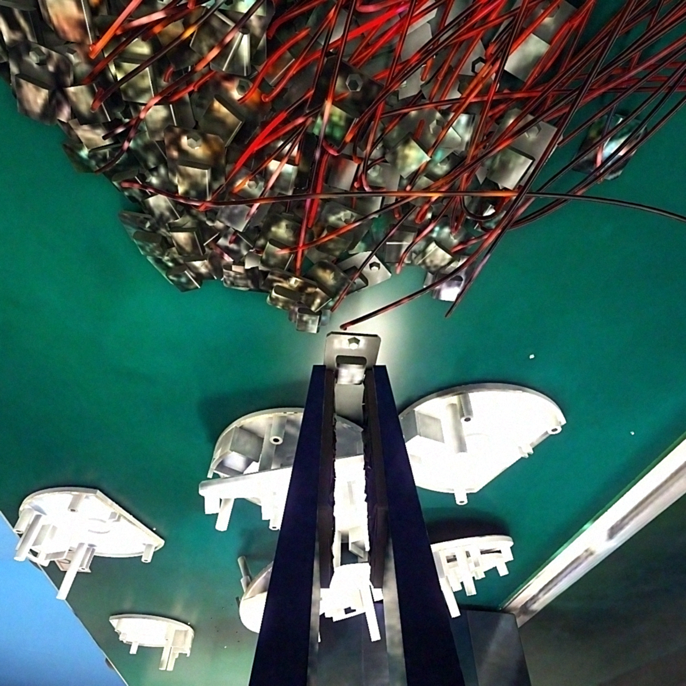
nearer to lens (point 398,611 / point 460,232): point 398,611
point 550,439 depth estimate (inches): 9
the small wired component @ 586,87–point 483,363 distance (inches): 5
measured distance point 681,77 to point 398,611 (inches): 5
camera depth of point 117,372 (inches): 8
